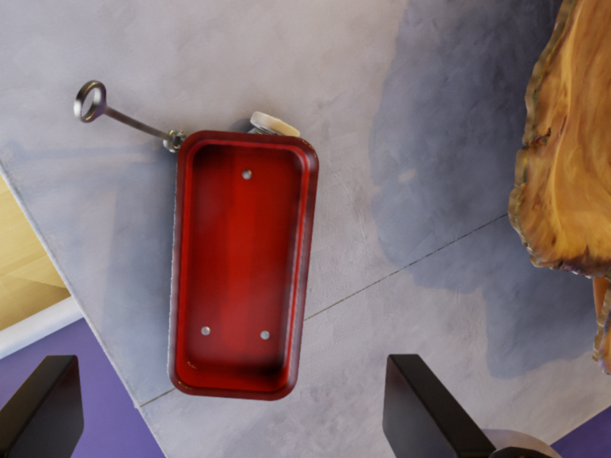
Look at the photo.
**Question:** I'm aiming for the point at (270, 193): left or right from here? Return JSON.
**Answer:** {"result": "right"}

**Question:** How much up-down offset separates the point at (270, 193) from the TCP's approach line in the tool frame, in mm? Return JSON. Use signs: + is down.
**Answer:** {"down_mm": -37}

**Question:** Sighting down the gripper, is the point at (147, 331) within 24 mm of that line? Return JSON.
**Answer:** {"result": false}

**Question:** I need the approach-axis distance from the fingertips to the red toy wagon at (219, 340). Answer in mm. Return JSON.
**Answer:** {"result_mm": 67}

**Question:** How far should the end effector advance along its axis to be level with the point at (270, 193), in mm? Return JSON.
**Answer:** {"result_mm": 71}

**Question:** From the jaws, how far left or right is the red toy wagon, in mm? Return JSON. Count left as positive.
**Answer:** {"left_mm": 6}

